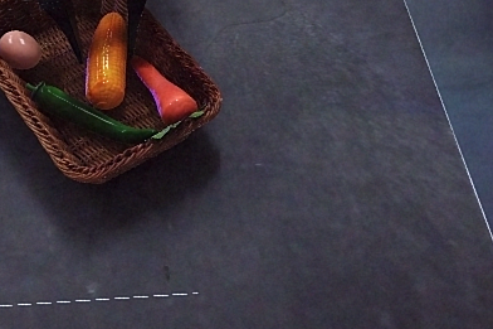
Would the orange corn cob make it through a 80mm-wide passage? (Y/N)
Y
What depth would a depth sensor at the camera report for the orange corn cob in mm? Tell me briefly.
Maybe 947mm.
open gripper how much for the pinkish brown egg in mm? Tell me briefly.
Somewhere near 53mm.
